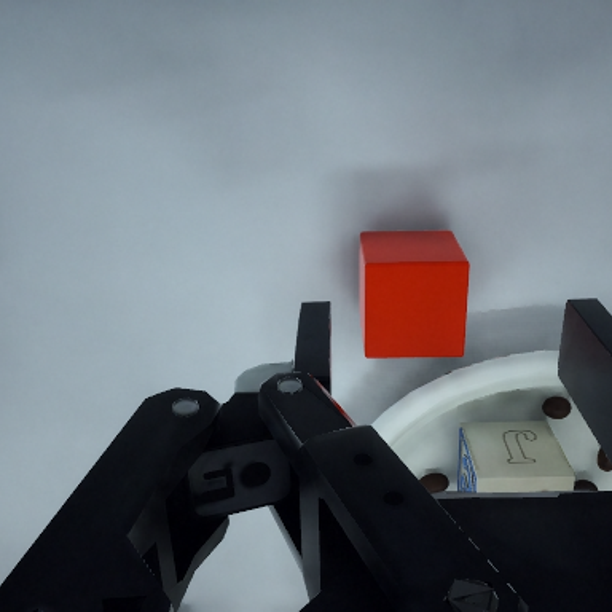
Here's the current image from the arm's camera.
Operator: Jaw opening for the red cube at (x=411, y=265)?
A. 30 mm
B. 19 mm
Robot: A
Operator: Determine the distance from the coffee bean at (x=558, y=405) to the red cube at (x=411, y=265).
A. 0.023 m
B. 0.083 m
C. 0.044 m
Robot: B
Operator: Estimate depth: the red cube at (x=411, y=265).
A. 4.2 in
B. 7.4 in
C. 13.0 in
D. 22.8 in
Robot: B
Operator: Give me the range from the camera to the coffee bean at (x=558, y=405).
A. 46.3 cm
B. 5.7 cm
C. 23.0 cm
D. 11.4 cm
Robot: C
